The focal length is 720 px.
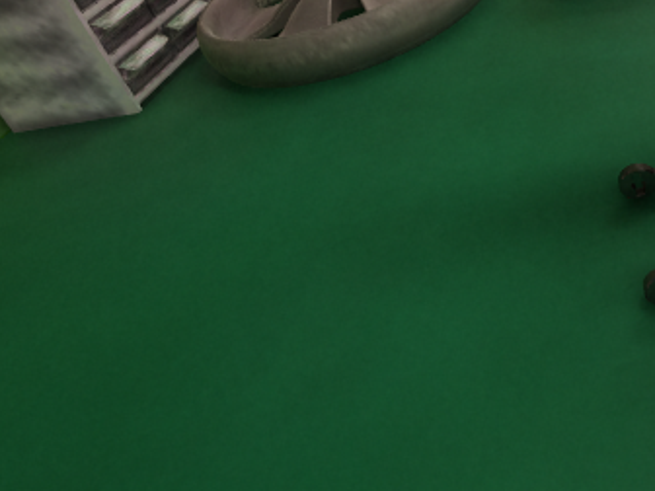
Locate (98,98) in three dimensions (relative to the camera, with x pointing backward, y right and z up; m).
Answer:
(-0.689, -0.198, 0.135)

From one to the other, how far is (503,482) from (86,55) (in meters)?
0.532

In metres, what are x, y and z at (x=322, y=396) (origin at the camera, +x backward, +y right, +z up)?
(-0.341, 0.001, -0.065)

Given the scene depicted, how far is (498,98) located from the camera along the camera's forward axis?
47.0cm

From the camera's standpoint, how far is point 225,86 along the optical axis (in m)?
0.662

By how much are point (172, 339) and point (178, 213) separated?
125mm

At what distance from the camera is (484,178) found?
410 mm

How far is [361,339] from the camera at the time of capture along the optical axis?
0.356 metres

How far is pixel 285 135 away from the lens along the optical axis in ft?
1.792

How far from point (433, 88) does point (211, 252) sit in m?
0.191

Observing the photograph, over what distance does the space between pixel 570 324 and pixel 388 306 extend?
94mm

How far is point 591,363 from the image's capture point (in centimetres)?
28.9

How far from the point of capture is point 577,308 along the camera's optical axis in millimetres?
311

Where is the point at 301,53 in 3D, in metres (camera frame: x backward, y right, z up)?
(-0.574, -0.020, 0.153)

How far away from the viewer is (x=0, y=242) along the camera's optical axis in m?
0.585

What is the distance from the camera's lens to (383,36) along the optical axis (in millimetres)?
559
